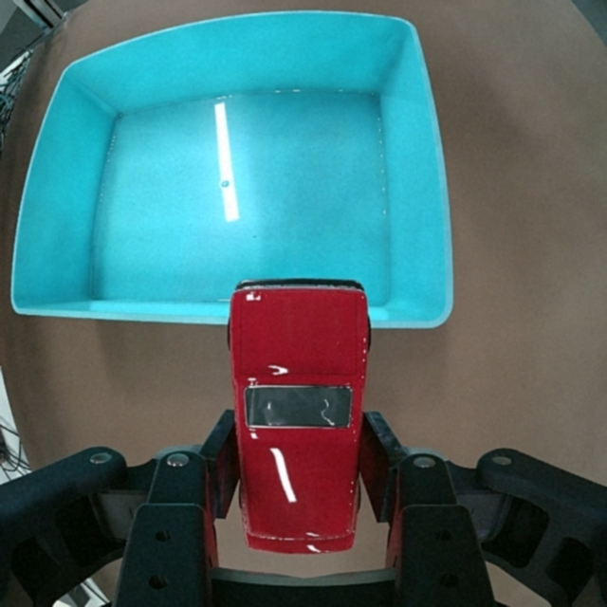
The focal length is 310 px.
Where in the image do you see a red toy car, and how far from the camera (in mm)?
[272,322], 90 mm

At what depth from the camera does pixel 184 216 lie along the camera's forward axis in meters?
0.260

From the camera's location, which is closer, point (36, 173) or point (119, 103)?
point (36, 173)

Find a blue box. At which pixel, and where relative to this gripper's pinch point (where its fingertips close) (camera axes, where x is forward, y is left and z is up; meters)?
(126, 148), offset (0.157, 0.190, 0.216)

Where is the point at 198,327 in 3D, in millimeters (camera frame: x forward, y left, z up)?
(264, 94, -22)

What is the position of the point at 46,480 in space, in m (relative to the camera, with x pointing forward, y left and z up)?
(0.039, 0.052, -0.036)

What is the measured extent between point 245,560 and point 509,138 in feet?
1.870

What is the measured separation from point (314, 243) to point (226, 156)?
0.395ft

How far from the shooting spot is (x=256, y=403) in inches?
3.34

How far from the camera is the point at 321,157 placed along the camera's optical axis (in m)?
0.257

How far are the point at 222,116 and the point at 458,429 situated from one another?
390 mm

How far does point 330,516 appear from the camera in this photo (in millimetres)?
77

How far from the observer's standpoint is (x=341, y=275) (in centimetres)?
25.6

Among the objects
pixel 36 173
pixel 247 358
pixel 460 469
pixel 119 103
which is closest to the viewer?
pixel 460 469

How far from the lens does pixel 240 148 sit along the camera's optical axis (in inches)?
10.18

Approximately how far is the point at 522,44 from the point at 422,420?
0.547 meters

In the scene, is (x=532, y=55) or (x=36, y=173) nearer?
(x=36, y=173)

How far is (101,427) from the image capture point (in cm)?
26.7

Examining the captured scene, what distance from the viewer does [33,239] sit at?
18.4 centimetres
